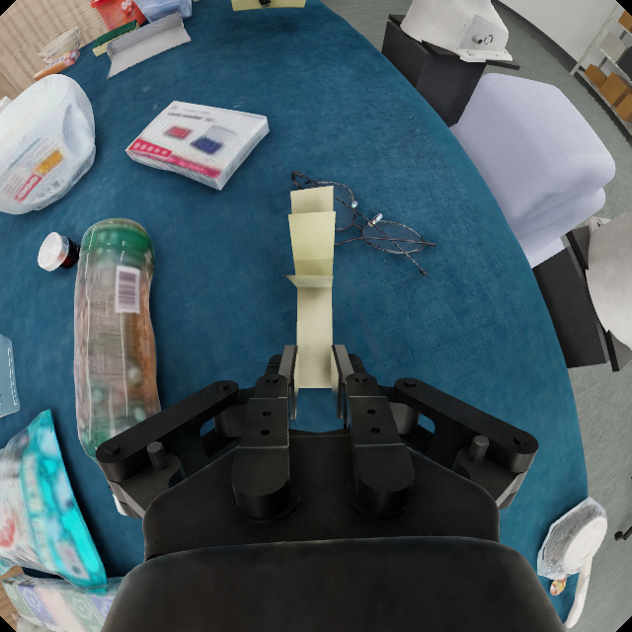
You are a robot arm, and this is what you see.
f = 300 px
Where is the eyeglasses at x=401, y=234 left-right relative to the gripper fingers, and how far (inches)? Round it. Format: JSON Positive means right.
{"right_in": 3}

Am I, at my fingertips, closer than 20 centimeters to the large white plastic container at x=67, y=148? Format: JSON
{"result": false}

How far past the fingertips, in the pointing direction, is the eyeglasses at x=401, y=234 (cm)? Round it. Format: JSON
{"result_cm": 11}

